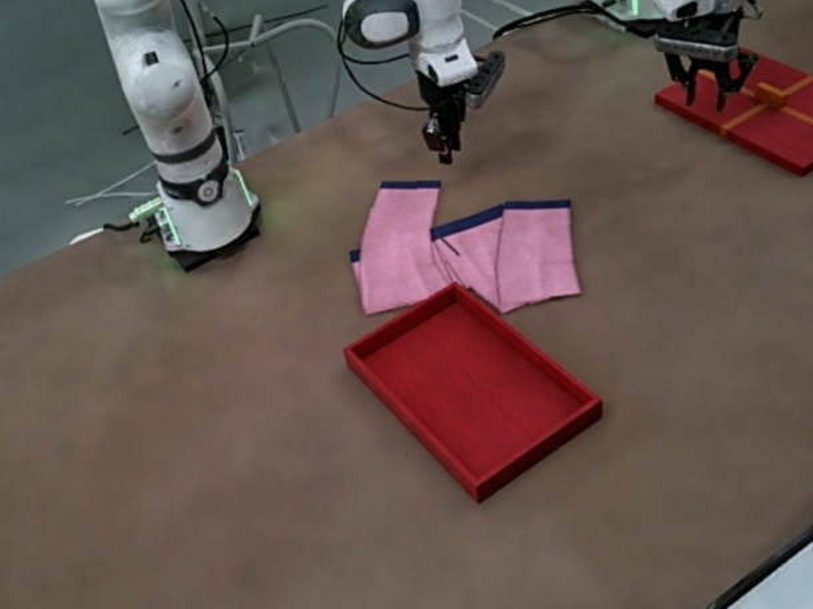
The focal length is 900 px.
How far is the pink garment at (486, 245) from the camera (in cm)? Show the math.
Real size: about 34.6 cm
Endpoints: (360, 247), (571, 245)
Size in the image = sqrt((571 - 360)^2 + (247 - 245)^2) = 211 px
Depth = focal length * real size / size in the image = 900 * 34.6 / 211 = 147.6 cm
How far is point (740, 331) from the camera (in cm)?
125.6
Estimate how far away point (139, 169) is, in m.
3.201
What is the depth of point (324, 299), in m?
1.463
